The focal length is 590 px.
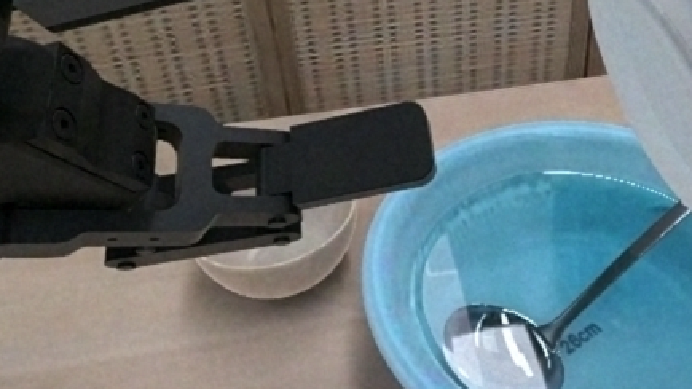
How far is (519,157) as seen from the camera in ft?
1.359

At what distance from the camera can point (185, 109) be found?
15.8 centimetres

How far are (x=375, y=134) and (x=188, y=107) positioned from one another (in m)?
0.050

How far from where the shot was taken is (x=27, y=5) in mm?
74

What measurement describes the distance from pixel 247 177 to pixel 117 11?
111 mm

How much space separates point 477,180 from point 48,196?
1.045ft

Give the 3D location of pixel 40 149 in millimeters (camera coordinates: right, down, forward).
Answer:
(-54, -9, 114)

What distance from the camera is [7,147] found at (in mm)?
111

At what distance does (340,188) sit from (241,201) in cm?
2.5

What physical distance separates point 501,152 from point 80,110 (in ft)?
1.104

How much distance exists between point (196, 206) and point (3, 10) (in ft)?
0.263

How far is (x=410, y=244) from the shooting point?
1.208 ft

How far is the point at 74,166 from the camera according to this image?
122mm

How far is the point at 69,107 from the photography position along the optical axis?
11.6 cm

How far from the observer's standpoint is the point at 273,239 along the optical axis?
0.182 meters

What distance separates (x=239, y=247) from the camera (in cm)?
18.7

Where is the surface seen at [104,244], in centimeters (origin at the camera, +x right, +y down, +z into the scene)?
(-5.6, 1.0, 15.1)

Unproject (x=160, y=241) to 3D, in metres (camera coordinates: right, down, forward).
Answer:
(-0.044, 0.010, 0.154)
